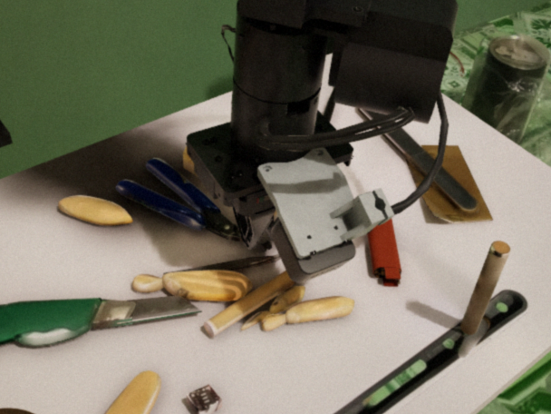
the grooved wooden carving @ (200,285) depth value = 50.9 centimeters
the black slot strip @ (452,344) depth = 50.1 centimeters
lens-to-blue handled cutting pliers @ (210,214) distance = 57.4 centimeters
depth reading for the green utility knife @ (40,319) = 48.0 centimeters
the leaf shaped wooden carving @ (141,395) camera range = 44.8 centimeters
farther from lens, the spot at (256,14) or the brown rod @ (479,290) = the brown rod @ (479,290)
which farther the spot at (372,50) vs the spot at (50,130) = the spot at (50,130)
